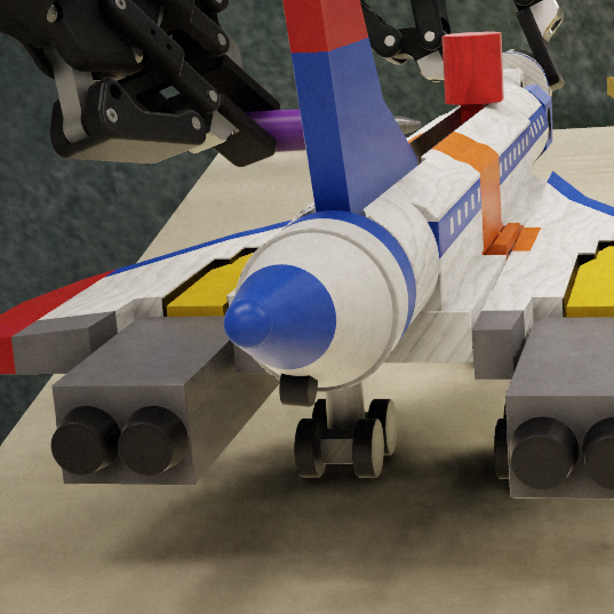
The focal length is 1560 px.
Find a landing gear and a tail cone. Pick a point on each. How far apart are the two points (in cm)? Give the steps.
Landing gear: pixel (339, 432), depth ≈ 48.1 cm
Tail cone: pixel (302, 296), depth ≈ 29.2 cm
Gap in the image plane ≈ 4.4 cm
Depth gap = 48.1 - 29.2 = 18.9 cm
Straight-line distance = √(gap in the image plane² + depth gap²) = √(4.4² + 18.9²) = 19.4 cm
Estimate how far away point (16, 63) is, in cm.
132.5
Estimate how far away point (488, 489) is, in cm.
46.3
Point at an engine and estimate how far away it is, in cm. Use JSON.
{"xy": [563, 433], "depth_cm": 34.5}
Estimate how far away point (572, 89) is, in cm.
134.5
